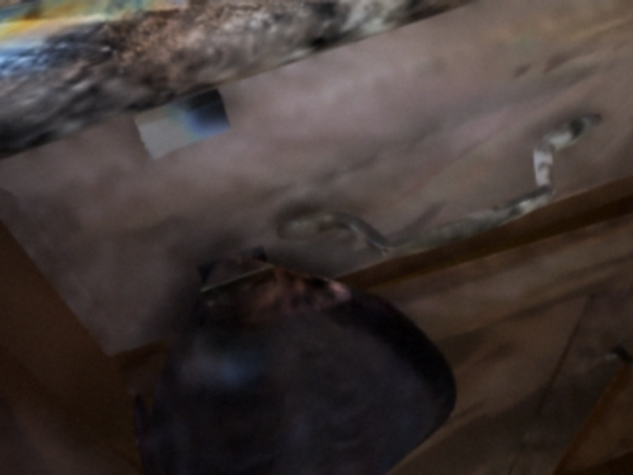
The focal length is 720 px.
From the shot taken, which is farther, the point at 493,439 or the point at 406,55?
the point at 493,439

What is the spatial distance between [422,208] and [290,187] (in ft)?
0.217

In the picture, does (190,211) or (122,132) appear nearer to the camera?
(122,132)

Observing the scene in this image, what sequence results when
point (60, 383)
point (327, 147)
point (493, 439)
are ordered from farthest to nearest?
point (493, 439), point (60, 383), point (327, 147)

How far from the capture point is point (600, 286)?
0.392m

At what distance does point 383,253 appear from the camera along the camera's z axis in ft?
0.830

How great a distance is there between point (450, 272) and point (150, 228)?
0.173 m

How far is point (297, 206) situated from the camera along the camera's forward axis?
0.871 feet

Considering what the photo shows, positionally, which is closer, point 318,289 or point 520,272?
point 318,289

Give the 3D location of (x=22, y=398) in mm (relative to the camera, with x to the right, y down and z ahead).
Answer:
(-128, 70, 307)

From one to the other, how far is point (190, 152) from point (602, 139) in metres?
0.173

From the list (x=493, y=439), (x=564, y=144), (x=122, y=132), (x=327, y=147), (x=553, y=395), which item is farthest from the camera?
(x=493, y=439)

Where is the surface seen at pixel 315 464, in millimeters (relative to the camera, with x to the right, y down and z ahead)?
(-1, 118, 376)

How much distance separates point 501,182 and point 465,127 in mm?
47

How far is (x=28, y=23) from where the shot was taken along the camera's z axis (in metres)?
0.147

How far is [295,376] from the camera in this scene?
0.292 metres

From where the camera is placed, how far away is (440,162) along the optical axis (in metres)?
0.274

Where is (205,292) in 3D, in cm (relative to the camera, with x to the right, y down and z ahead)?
(-3.9, 1.9, 24.9)

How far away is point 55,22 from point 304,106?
93mm

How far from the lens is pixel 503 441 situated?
2.034 feet

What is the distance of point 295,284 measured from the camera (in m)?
0.270

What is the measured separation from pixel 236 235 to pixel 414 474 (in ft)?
1.418

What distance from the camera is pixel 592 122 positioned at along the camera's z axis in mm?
272
